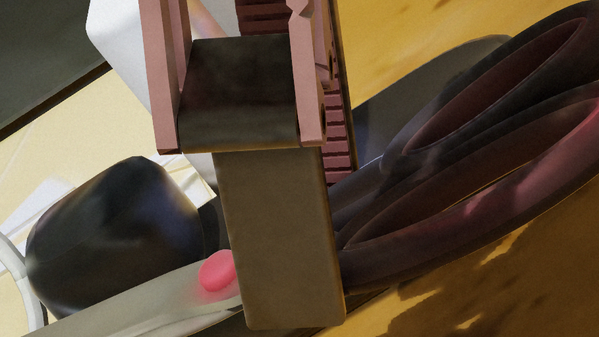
Camera-wise, the spot at (53, 188) or the spot at (230, 93), which is closer?
Options: the spot at (230, 93) | the spot at (53, 188)
=> the spot at (230, 93)
Say whether the spot at (198, 195) is located less than 0.4 m from the camera that shot this.
Options: No | Yes
=> No
In this image, which is closer: the spot at (103, 233) or the spot at (325, 243)?
Options: the spot at (325, 243) | the spot at (103, 233)
=> the spot at (325, 243)
how far between the spot at (453, 147) and the spot at (198, 195)
Options: 0.122 m | 0.241 m | 0.172 m
=> 0.172 m
Tell me the distance between the camera and the spot at (453, 147).
Options: 0.352 m | 0.538 m | 0.230 m
=> 0.538 m
Could you estimate how far the spot at (426, 111) is from the camera?
Options: 0.833 m | 0.556 m
=> 0.556 m
What's the distance between the spot at (325, 243) and the spot at (426, 111)?
Options: 0.036 m | 0.055 m | 0.084 m
=> 0.055 m
